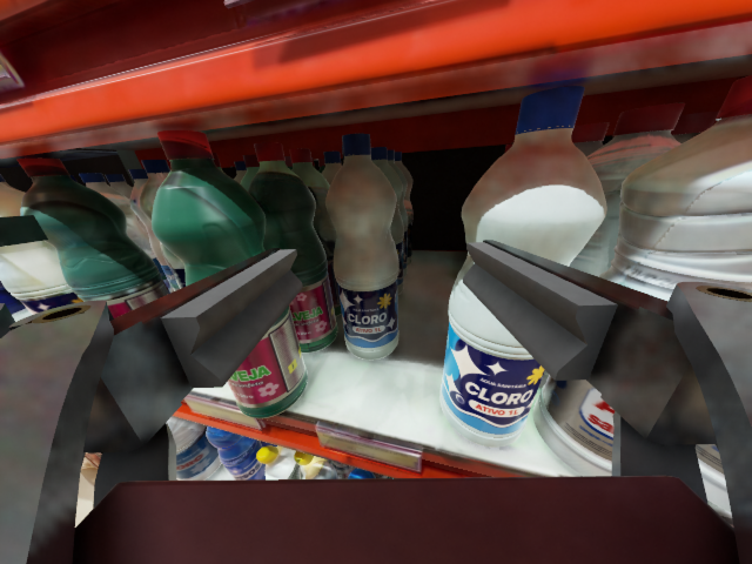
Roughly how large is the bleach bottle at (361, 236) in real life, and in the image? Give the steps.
Real size ≈ 23.1 cm
Edges: (359, 155), (366, 359)
Size in pixels = √((366 - 359)² + (359 - 155)²) = 204 px
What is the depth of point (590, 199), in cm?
11.0
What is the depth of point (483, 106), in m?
0.460
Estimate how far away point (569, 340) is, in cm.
5.2
